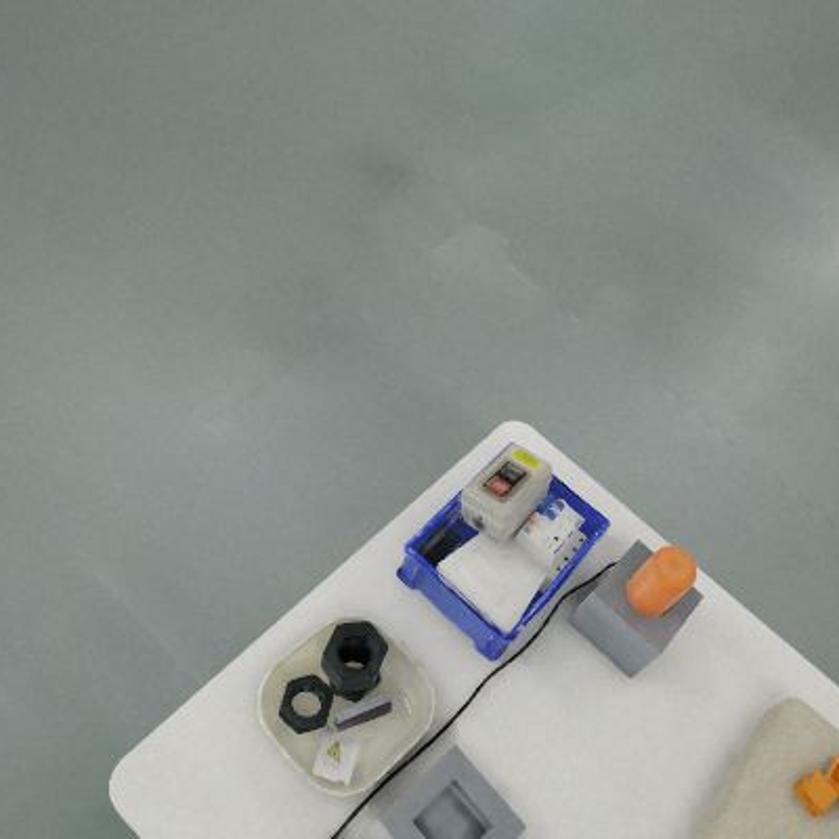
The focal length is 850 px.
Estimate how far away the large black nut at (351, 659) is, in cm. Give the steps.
Actual size ≈ 6.6 cm
Edges: (337, 688), (370, 623)
Size in the image = √((370 − 337)² + (688 − 623)²) = 73 px
Distance = focal length × actual size / size in the image = 850 × 6.6 / 73 = 76.8 cm
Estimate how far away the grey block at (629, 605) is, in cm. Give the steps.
Actual size ≈ 8.9 cm
Edges: (601, 581), (670, 640)
Size in the image = √((670 − 601)² + (640 − 581)²) = 91 px
Distance = focal length × actual size / size in the image = 850 × 8.9 / 91 = 83.1 cm
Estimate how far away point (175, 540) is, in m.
1.650
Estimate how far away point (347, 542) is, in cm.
173.5
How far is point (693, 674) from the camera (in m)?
0.926
